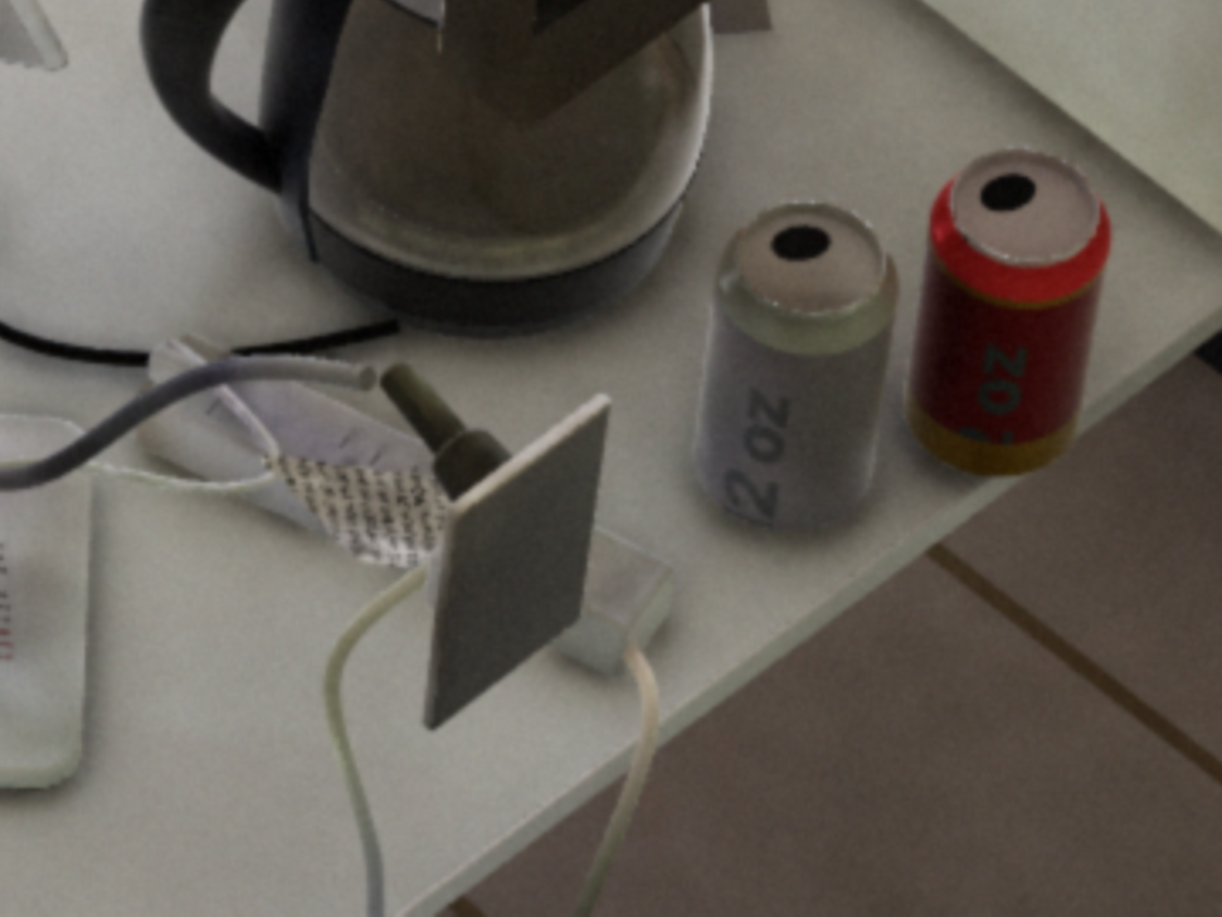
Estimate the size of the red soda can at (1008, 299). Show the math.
Real size: about 12.6 cm
Edge pixels: (979, 475), (1034, 150)
Size in pixels = sqrt((1034 - 979)^2 + (475 - 150)^2) = 330 px
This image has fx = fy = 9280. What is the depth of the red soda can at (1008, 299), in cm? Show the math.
Depth = focal length * real size / size in pixels = 9280 * 12.6 / 330 = 354.3 cm
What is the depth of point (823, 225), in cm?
332.5
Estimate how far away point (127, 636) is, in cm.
333.8
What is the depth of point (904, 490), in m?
3.40
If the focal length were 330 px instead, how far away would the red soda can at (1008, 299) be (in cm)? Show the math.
Depth = focal length * real size / size in pixels = 330 * 12.6 / 330 = 12.6 cm
